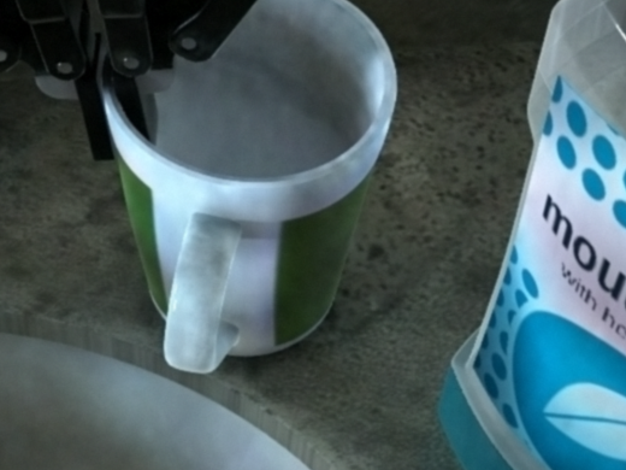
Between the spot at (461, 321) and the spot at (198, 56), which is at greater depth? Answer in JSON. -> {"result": "spot at (461, 321)"}
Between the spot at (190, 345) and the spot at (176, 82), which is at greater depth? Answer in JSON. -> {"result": "spot at (176, 82)"}
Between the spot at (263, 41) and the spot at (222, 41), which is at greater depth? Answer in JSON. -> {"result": "spot at (263, 41)"}
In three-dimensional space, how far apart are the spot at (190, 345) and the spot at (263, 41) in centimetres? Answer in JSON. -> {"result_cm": 12.3}
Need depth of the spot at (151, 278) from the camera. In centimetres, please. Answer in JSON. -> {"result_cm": 45.0}
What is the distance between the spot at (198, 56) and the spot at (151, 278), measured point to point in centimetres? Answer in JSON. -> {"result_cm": 10.2}
